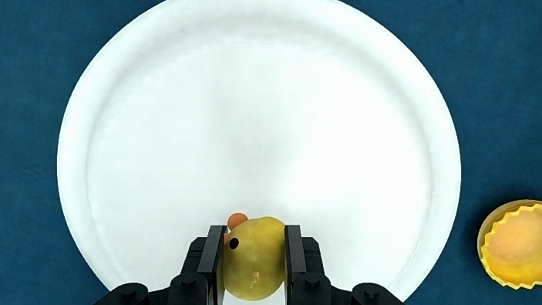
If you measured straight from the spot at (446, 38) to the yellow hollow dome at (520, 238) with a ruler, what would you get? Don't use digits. one hundred thirteen millimetres
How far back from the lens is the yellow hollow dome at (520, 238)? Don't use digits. two hundred forty-four millimetres
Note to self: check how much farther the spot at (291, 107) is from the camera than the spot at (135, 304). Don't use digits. sixty-six millimetres
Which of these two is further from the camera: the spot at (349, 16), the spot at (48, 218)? the spot at (48, 218)
